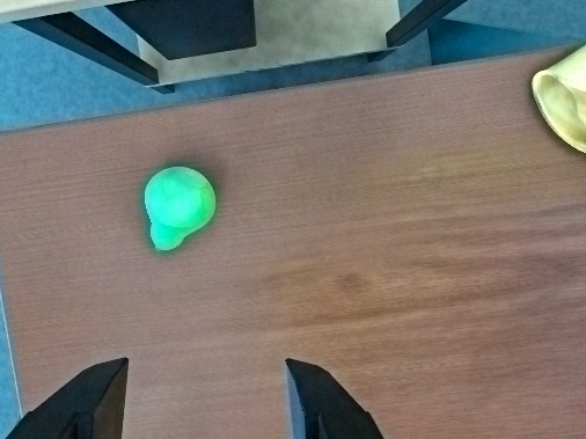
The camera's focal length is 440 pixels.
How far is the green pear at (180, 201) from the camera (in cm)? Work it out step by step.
True span ~ 4.0 cm
Edges: (174, 166), (186, 235)
Span in the image = sqrt((186 - 174)**2 + (235 - 166)**2) = 70 px
Depth = focal length * true span / span in the image = 440 * 4.0 / 70 = 25.1 cm
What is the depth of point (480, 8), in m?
0.910
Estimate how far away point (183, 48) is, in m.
0.729
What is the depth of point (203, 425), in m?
0.286
